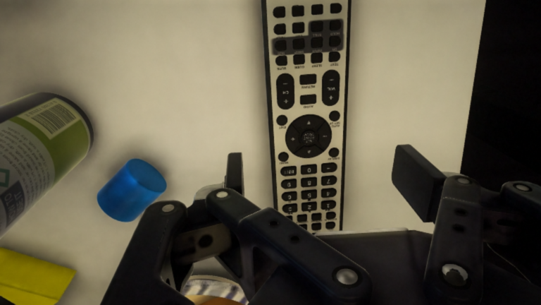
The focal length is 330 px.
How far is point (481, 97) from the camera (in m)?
0.579
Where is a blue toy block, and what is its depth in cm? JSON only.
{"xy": [147, 180], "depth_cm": 21.6}
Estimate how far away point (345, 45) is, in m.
0.189
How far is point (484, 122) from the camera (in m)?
0.577
